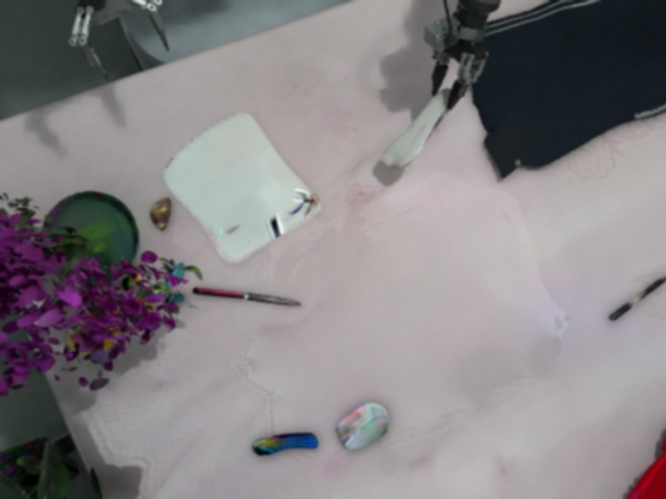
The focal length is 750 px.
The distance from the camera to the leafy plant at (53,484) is one hundred twenty-two centimetres.
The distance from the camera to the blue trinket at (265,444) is one hundred thirty-three centimetres.
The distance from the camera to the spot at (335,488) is one hundred thirty-three centimetres.
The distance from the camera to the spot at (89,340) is one hundred eleven centimetres.
